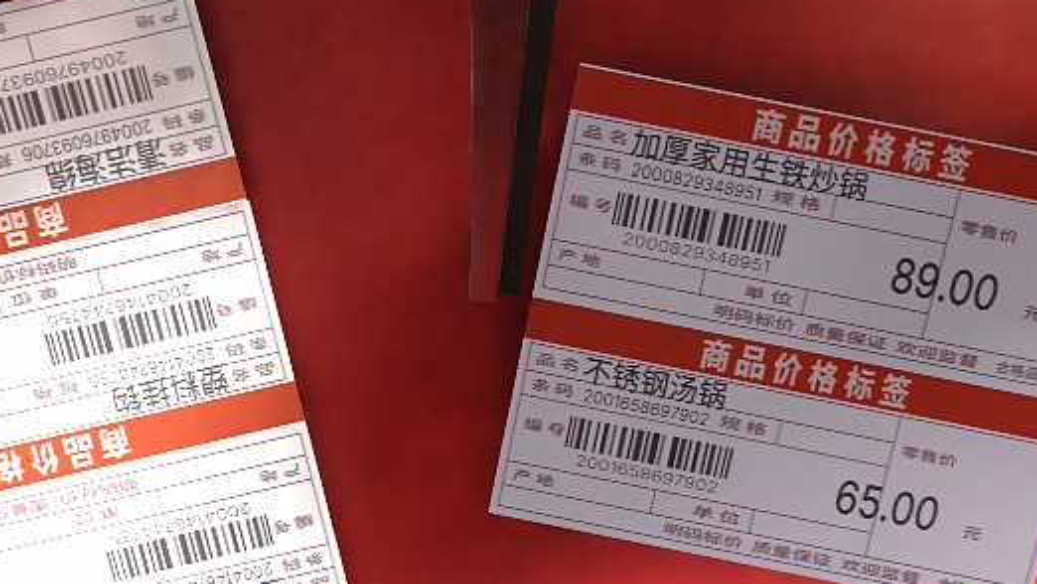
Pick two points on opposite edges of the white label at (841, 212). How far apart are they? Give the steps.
Actual size ≈ 3.8 cm
Edges: (814, 349), (860, 117)
Apparent size = sqrt((860 - 814)^2 + (349 - 117)^2) = 237 px
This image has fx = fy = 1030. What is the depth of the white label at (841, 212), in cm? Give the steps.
Depth = focal length * actual size / apparent size = 1030 * 3.8 / 237 = 16.5 cm
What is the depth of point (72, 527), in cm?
17.3
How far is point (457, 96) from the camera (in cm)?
16.8
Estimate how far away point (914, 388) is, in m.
0.170
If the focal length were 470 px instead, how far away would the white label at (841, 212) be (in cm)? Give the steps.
Depth = focal length * actual size / apparent size = 470 * 3.8 / 237 = 7.5 cm
